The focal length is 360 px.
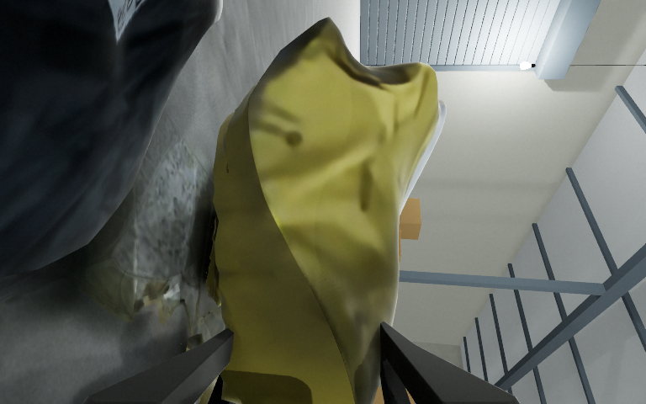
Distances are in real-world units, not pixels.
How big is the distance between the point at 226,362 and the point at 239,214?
0.053 metres

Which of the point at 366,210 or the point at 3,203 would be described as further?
the point at 3,203

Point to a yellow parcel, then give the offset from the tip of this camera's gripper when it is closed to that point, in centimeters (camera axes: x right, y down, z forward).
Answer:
(333,159), offset (0.9, -7.5, -0.5)

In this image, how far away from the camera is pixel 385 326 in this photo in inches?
5.73

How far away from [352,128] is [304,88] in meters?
0.027

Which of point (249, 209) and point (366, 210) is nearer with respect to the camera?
point (249, 209)

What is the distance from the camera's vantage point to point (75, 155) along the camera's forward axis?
8.59 inches

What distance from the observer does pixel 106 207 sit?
28.1cm

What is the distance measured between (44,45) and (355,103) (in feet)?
0.498

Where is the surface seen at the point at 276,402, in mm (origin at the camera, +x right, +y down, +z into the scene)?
(-16, 67, 122)

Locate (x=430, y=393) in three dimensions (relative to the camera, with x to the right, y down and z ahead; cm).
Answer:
(2.6, 4.7, 9.0)

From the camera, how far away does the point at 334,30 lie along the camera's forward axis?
0.172 metres

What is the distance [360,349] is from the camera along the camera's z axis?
12.3cm

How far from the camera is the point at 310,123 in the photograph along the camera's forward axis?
0.497ft

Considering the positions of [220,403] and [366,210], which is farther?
[366,210]

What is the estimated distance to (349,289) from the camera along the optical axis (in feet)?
0.438

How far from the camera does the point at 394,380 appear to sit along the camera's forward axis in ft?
0.458

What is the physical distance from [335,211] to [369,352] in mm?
54
